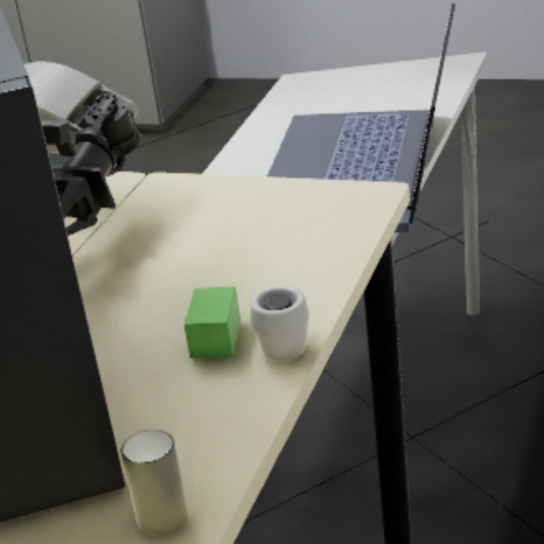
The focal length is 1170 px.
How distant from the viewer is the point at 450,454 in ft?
7.725

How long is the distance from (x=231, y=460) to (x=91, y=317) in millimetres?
355

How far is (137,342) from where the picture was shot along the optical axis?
137.4 centimetres

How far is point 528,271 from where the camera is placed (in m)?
2.929

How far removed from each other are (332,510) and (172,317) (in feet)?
3.136

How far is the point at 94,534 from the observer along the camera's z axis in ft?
3.569

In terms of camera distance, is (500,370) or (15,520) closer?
(15,520)

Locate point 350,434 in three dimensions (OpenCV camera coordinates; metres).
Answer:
(0.163, 0.339, 2.445)

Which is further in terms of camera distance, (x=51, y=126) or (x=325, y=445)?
(x=325, y=445)

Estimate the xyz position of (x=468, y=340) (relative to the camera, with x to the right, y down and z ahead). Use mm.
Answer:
(448, 157, 2697)

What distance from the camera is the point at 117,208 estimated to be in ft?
5.556

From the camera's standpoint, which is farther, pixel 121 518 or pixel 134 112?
pixel 134 112

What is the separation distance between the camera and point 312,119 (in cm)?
228.9

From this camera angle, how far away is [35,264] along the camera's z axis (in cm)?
100.2

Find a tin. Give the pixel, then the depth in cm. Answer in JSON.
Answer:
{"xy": [159, 467], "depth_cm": 103.9}

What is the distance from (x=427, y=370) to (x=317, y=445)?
0.346 m

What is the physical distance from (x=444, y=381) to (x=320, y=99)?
66.9 cm

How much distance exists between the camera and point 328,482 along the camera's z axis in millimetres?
2320

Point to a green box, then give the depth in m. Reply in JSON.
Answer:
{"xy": [215, 330], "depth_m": 1.306}
